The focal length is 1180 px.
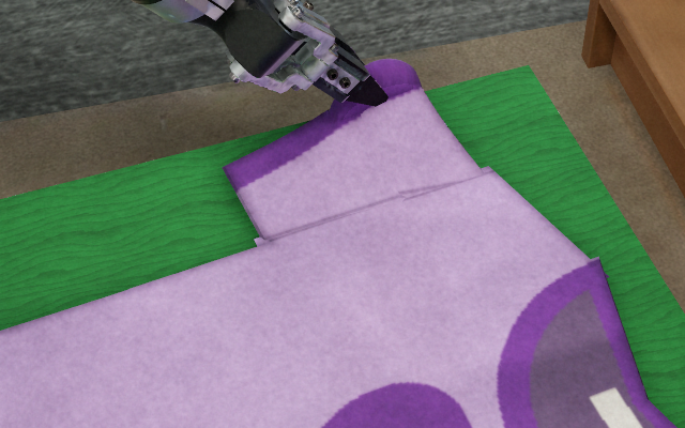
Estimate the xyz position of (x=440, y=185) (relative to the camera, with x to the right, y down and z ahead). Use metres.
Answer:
(0.049, -0.014, 0.594)

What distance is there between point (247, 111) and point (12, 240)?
0.729ft

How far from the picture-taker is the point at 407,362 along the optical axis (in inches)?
20.78

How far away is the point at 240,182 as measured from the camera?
59.4 centimetres

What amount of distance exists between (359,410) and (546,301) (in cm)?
10.3

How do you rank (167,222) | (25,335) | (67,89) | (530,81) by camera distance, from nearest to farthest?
(25,335), (167,222), (530,81), (67,89)

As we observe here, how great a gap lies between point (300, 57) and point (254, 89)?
0.759 feet

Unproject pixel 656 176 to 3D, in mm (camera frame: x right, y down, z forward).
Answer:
(191, -23, 719)

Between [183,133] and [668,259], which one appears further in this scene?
[183,133]

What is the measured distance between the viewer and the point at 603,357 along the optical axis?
0.53 meters

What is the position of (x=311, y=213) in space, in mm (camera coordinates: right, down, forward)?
(-15, 0, 585)

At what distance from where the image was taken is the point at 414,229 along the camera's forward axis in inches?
22.70

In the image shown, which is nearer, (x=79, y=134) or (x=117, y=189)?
(x=117, y=189)

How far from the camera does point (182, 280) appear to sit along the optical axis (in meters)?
0.56

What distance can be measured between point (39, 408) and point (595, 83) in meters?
0.43

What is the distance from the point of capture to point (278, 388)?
1.711ft

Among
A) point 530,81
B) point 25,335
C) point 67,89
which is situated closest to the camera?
point 25,335

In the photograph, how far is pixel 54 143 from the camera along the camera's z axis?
756 mm

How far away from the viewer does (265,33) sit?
49.7 centimetres

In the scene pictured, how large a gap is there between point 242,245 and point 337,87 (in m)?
0.09

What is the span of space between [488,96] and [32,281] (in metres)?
0.26

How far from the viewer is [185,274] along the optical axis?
564 millimetres

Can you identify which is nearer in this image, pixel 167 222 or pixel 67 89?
pixel 167 222
